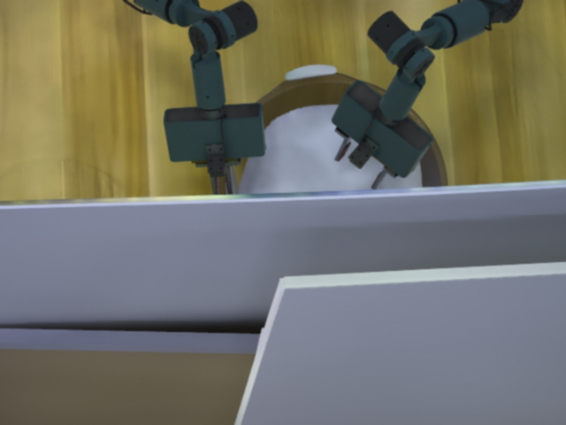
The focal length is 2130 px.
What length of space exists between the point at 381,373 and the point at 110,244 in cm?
35.7

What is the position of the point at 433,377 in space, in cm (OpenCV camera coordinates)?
(17.3, 18.9, 245.0)

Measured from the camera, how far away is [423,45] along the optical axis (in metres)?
3.234

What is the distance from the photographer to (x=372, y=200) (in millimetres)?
2137

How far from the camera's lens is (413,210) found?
219.6cm

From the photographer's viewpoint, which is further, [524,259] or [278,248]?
[524,259]

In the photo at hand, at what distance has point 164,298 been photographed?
8.657ft

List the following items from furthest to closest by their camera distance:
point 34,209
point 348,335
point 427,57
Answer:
1. point 427,57
2. point 348,335
3. point 34,209

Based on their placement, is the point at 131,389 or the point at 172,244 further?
the point at 131,389

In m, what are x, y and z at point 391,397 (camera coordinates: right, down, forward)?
(0.128, 0.218, 2.525)

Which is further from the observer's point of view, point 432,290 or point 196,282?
point 196,282

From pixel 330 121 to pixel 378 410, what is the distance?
1009 mm

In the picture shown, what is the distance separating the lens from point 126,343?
2.759 metres

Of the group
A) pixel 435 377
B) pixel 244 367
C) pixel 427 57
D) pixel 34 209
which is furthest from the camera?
pixel 427 57

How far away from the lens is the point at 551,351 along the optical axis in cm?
237.6

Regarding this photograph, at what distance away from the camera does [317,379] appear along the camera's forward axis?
2.413 metres

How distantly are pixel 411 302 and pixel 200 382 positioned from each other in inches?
35.37

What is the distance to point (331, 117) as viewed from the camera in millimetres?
3522

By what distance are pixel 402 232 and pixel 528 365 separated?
24.8 cm

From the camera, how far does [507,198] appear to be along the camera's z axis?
217.7 cm

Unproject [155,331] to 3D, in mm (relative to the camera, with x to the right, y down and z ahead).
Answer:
(-174, 162, 2907)

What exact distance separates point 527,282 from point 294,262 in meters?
0.406

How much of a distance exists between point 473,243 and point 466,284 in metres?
0.310
